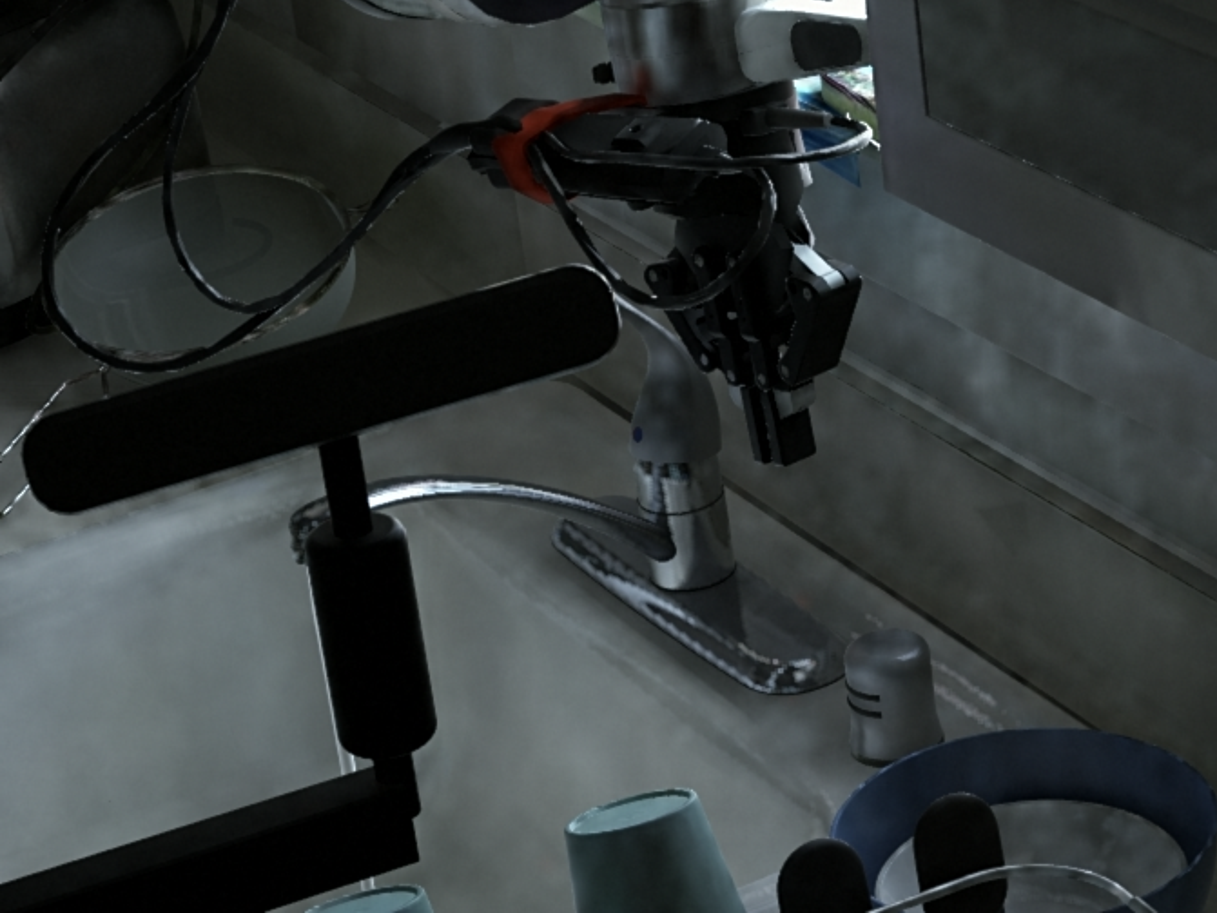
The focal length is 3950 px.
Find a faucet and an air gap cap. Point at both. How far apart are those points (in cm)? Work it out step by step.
Faucet: at (700, 594), depth: about 204.4 cm
Air gap cap: at (871, 683), depth: about 187.3 cm
Offset across the image: about 8.7 cm
Depth offset = 204.4 - 187.3 = 17.1 cm
Distance = sqrt(offset across the image^2 + depth offset^2) = sqrt(8.7^2 + 17.1^2) = 19.2 cm
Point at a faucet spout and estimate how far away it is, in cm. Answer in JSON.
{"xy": [579, 507], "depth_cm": 198.0}
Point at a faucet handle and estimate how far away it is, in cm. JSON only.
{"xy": [671, 418], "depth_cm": 201.4}
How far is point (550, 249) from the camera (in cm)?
240.6
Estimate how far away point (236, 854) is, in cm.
115.7
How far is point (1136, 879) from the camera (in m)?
1.746
